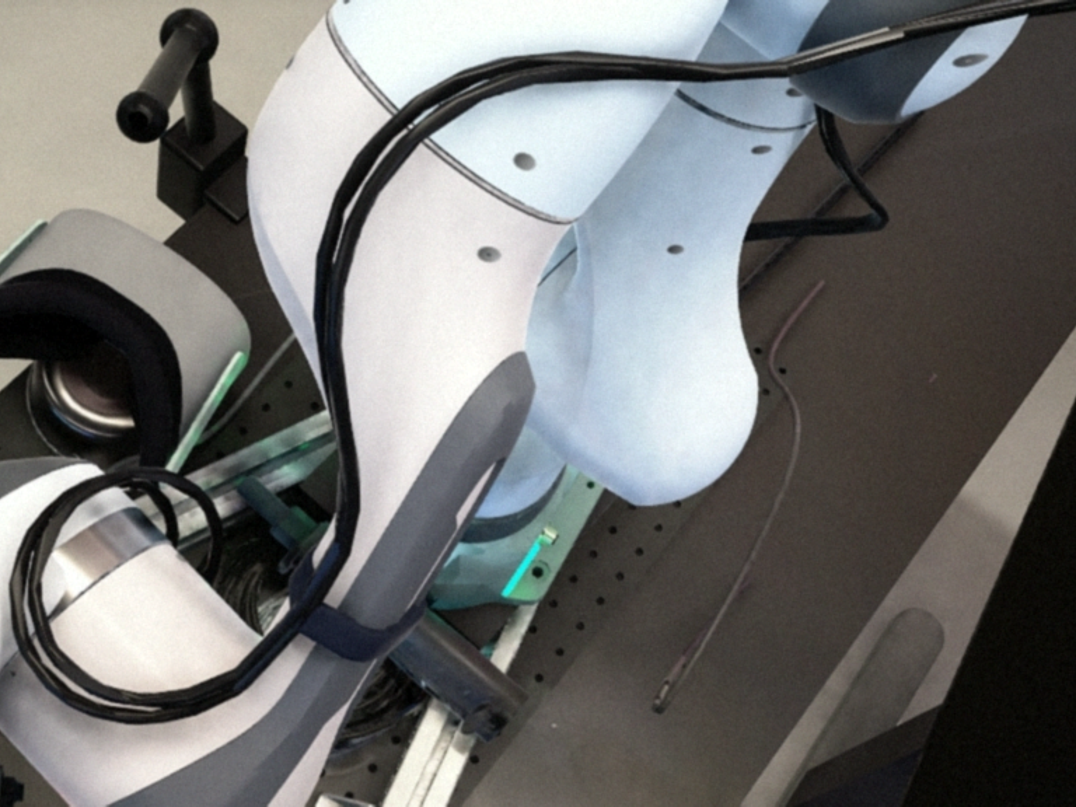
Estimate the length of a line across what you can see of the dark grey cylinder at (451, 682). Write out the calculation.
Physical span ≈ 4.3 cm
Endpoints: (437, 700), (479, 651)
Span in the image = sqrt((479 - 437)^2 + (700 - 651)^2) = 65 px
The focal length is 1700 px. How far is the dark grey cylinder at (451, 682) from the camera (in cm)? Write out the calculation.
Depth = focal length * physical span / span in the image = 1700 * 4.3 / 65 = 112.5 cm
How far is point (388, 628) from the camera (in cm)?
61.3
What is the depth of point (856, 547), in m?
1.329
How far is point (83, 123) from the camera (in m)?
2.119
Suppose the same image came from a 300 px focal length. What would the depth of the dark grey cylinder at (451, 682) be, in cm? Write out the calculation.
Depth = focal length * physical span / span in the image = 300 * 4.3 / 65 = 19.8 cm
